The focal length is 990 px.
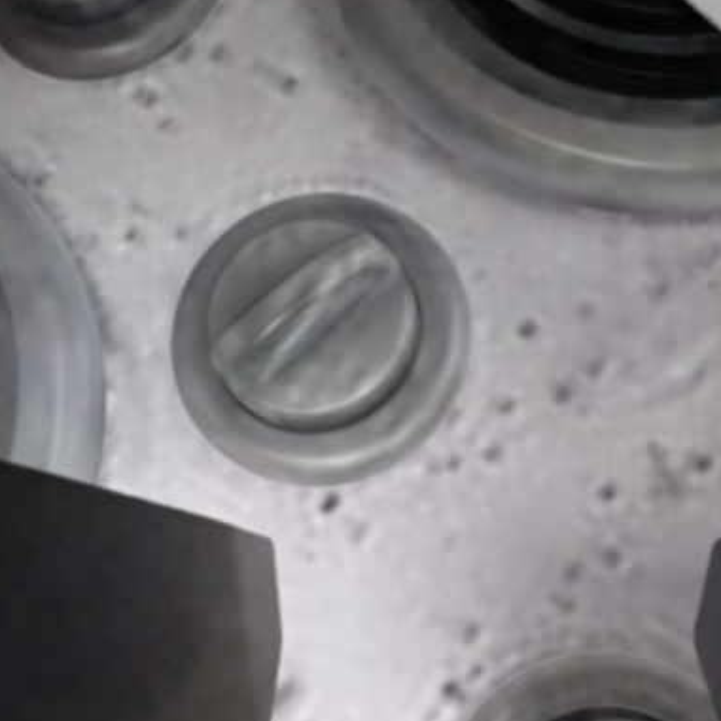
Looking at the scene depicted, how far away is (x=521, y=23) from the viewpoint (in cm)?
17.0

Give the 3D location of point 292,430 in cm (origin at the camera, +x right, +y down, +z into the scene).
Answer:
(-1.2, 1.2, 17.2)

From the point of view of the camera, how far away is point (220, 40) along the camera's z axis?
201 millimetres

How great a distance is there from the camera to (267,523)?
0.560ft

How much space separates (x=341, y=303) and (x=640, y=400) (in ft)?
0.175

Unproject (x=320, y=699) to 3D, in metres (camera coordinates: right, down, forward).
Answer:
(-0.007, 0.056, 0.161)

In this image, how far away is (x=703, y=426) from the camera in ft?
0.537

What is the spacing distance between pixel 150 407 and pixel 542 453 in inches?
2.78

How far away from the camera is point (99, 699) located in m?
0.038

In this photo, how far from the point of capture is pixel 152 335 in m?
0.185

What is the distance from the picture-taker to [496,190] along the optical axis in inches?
7.18

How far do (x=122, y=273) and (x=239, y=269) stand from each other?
0.097ft

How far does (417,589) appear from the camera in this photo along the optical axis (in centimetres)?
16.3

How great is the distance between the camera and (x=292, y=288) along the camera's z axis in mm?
159

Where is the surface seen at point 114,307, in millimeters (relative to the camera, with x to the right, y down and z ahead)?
(-46, -10, 188)

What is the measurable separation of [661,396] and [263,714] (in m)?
0.112

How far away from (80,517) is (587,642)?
135 mm

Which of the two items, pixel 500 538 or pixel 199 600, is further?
pixel 500 538

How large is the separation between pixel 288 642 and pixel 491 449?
0.047m

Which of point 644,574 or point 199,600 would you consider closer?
point 199,600
